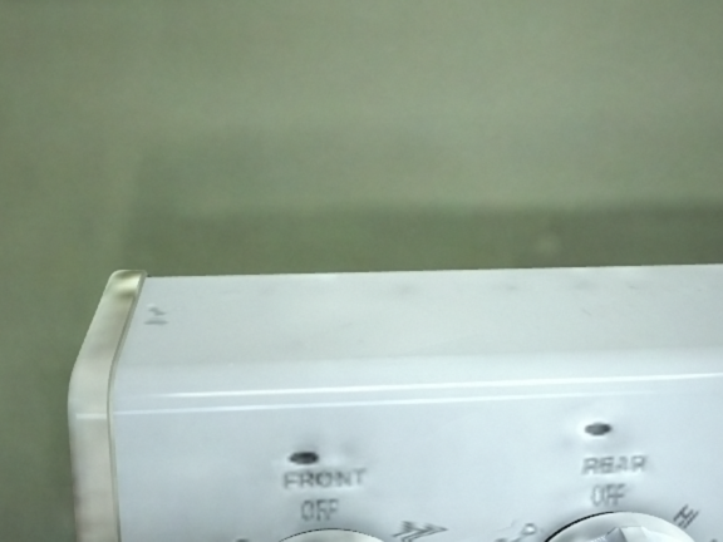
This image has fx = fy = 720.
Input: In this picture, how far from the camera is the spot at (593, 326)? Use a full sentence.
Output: The image puts the spot at (593, 326) at a depth of 18.9 cm.
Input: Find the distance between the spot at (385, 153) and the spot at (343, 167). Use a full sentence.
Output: The segment joining the spot at (385, 153) and the spot at (343, 167) has a length of 1.8 cm.
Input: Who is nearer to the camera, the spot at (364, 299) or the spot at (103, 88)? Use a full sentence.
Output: Of the spot at (103, 88) and the spot at (364, 299), the one nearer the lens is the spot at (364, 299).
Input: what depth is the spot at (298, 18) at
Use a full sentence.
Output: Looking through the camera, the spot at (298, 18) is about 25.4 cm away.
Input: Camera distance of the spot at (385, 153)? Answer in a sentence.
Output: The distance between the camera and the spot at (385, 153) comes out to 28.1 cm.
